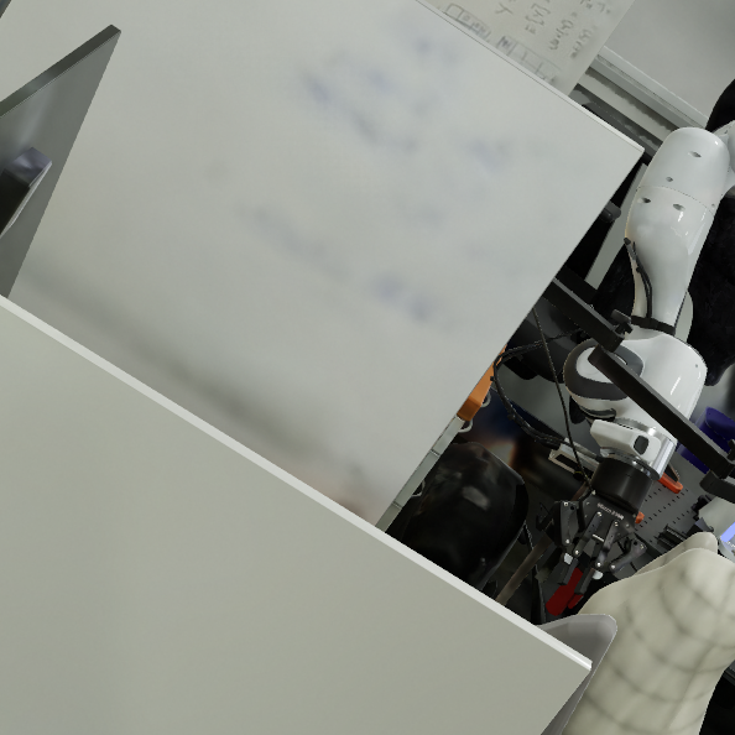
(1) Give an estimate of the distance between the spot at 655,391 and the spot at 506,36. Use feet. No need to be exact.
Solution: Roughly 4 ft.
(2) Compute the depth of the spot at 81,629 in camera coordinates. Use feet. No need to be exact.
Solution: The spot at 81,629 sits about 9 ft away.
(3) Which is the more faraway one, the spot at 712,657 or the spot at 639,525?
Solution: That's the spot at 639,525.
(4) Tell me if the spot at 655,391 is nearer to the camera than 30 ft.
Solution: yes
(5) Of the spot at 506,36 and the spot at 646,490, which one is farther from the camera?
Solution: The spot at 506,36 lies farther out.
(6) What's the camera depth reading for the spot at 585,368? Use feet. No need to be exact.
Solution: Looks like 14 ft.
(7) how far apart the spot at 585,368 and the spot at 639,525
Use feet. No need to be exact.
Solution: Approximately 1 ft.
